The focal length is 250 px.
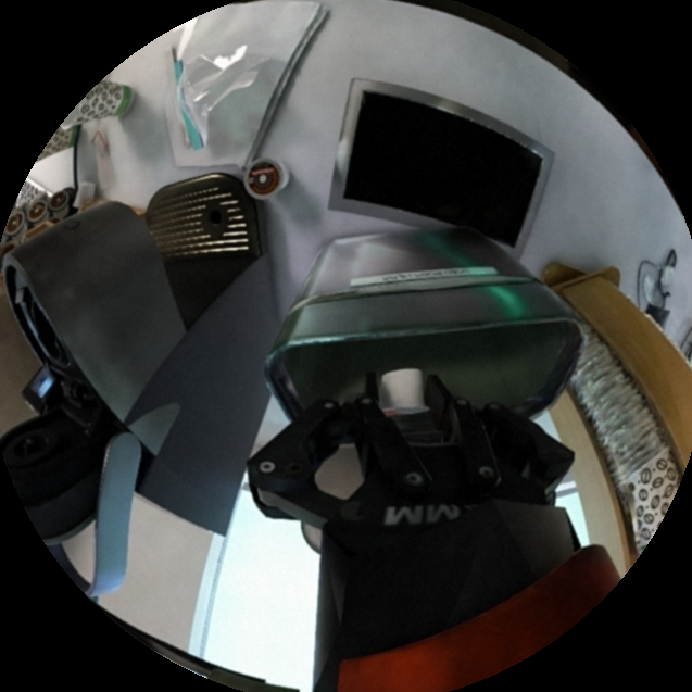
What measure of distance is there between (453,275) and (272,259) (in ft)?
0.865

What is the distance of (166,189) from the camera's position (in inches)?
9.10

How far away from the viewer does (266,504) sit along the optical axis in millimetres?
75

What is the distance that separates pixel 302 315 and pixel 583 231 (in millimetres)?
448

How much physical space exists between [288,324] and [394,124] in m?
0.464

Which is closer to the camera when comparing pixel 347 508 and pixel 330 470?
pixel 347 508

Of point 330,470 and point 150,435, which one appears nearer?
point 150,435

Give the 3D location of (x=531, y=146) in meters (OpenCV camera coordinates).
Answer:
(0.245, -0.264, 0.185)

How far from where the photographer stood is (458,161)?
0.363 meters

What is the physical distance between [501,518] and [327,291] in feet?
0.589

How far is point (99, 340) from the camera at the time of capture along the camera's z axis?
0.089 metres

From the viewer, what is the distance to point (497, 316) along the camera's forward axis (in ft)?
0.413

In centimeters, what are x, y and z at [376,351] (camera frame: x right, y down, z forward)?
(3.5, 0.6, 28.8)

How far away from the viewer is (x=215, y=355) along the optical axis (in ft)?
0.726

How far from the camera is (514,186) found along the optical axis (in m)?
0.298

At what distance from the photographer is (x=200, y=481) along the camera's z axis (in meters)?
0.185

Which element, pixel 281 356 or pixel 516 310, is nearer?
pixel 516 310
